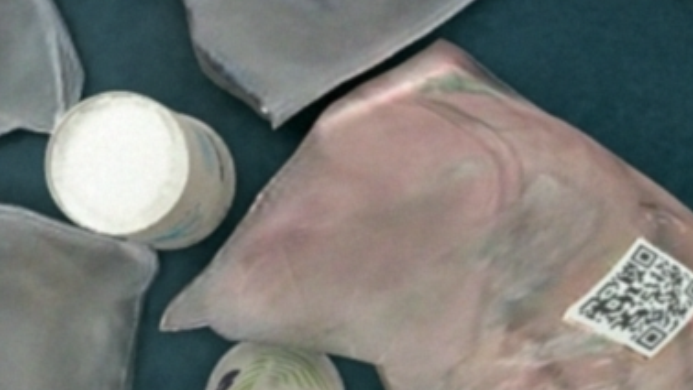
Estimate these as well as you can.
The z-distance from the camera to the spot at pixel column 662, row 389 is 22 centimetres.
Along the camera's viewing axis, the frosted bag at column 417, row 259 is 21 centimetres out.
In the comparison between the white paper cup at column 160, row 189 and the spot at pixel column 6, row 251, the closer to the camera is the white paper cup at column 160, row 189.
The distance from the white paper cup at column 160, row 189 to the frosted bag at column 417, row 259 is 11 centimetres.
